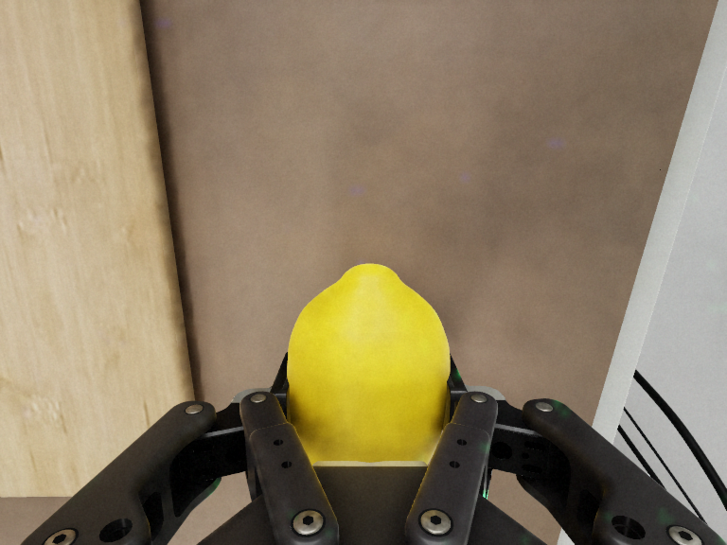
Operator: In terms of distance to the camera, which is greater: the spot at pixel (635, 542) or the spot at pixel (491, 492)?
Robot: The spot at pixel (491, 492) sits farther back.
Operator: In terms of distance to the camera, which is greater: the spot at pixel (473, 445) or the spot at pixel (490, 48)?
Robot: The spot at pixel (490, 48) sits farther back.
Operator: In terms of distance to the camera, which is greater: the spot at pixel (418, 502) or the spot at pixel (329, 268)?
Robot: The spot at pixel (329, 268) sits farther back.
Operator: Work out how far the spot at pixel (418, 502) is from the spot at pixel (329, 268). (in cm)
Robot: About 14.0 cm.
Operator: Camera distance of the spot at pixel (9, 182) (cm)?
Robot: Estimated at 19.1 cm.
